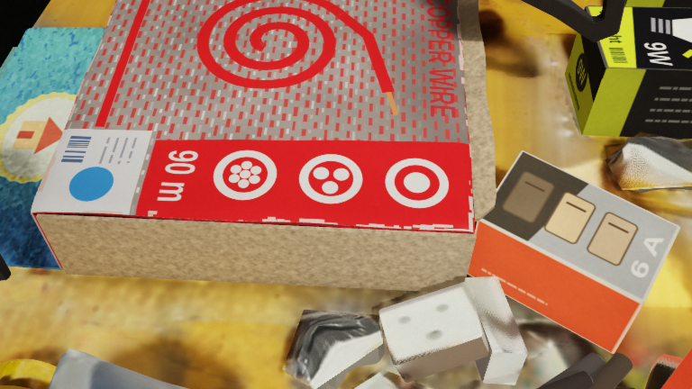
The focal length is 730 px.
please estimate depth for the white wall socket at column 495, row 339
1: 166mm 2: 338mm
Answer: 2: 338mm
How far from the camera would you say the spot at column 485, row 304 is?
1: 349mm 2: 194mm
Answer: 1: 349mm
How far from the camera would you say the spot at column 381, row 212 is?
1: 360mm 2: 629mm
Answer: 1: 360mm
